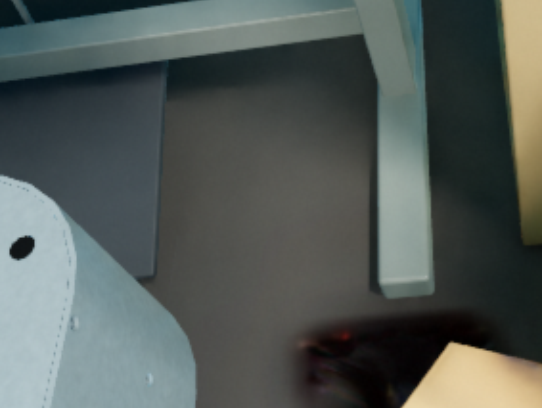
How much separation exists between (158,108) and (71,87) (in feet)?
0.333

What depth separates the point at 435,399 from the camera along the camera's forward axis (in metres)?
0.426

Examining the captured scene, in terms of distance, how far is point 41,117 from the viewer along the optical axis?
84.7cm

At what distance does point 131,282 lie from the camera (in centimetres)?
44.2

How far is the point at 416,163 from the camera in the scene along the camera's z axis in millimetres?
721

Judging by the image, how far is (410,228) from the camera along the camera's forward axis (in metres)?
0.689

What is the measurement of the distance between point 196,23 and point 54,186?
22.0 cm

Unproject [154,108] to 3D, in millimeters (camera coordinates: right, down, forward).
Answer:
(-113, -96, 810)

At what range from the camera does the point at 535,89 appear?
49.9 centimetres

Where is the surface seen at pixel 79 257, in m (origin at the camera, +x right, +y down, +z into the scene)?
(-0.085, 0.023, 0.379)

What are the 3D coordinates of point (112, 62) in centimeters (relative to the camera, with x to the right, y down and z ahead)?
(-14.8, -13.5, 77.7)

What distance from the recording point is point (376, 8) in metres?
0.669

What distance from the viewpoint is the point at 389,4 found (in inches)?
26.12

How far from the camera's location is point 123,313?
0.409 metres
